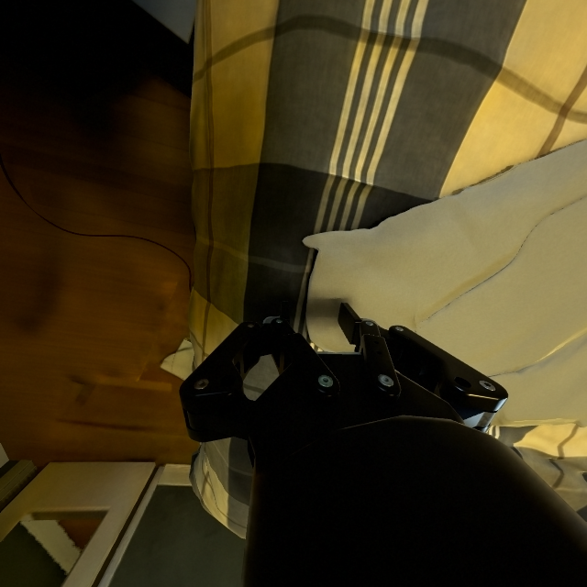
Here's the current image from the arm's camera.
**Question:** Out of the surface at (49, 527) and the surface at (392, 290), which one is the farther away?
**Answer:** The surface at (49, 527) is the farther one.

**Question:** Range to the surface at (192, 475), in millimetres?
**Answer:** Somewhere near 442 millimeters.

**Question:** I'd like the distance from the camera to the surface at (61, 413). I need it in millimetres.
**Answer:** It's roughly 1030 millimeters from the lens.

